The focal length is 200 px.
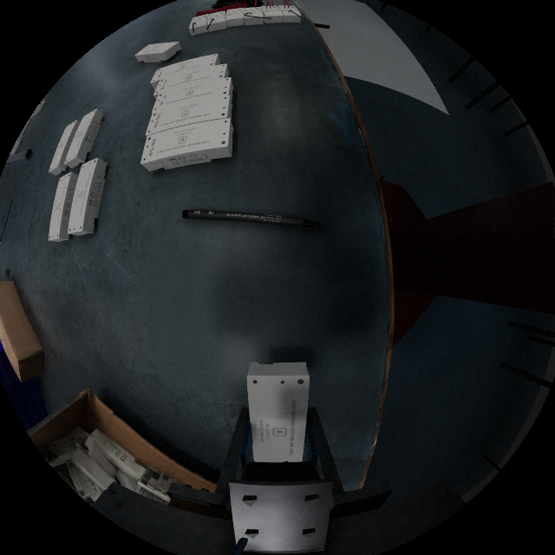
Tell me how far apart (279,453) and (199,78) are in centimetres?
38.5

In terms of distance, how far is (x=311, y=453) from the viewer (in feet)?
0.27

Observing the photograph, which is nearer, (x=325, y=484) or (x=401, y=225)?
(x=325, y=484)

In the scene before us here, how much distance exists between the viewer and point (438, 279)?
0.32 m

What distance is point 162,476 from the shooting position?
153 millimetres

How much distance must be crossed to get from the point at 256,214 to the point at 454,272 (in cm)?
34.5

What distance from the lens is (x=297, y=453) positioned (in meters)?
0.11

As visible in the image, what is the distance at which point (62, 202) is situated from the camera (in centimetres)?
14.8

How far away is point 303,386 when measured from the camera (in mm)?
109

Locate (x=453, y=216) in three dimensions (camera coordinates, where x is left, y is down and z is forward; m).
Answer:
(-0.344, -0.119, 0.278)

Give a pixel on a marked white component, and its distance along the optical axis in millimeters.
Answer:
(159, 154), 151 millimeters

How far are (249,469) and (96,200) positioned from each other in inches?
11.41

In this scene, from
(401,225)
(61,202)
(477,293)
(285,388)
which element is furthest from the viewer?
(401,225)

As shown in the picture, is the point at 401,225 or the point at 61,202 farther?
the point at 401,225

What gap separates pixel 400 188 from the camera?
0.58 metres

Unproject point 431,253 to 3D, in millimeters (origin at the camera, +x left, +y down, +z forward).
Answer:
(-280, -43, 295)

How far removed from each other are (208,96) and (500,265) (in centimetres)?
42.0

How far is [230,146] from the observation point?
0.16 meters
